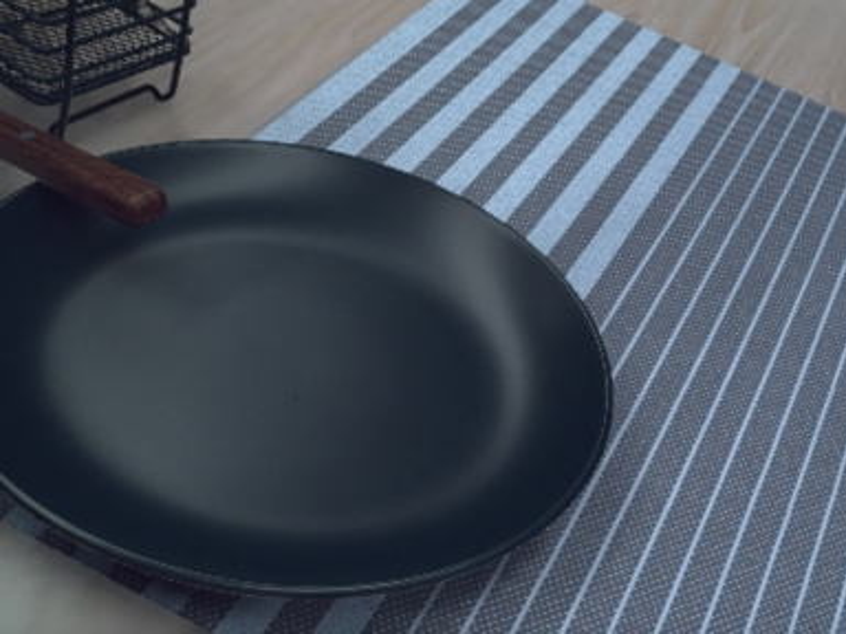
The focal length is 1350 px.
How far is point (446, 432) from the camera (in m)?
0.432
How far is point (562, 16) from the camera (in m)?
0.706
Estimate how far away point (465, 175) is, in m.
0.567
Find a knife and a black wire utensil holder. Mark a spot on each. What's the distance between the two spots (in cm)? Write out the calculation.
Knife: at (144, 197), depth ~ 42.2 cm
Black wire utensil holder: at (164, 58), depth ~ 52.5 cm
Offset in the image plane ~ 6.8 cm
Depth offset = 52.5 - 42.2 = 10.3 cm
Straight-line distance = sqrt(offset in the image plane**2 + depth offset**2) = sqrt(6.8**2 + 10.3**2) = 12.3 cm
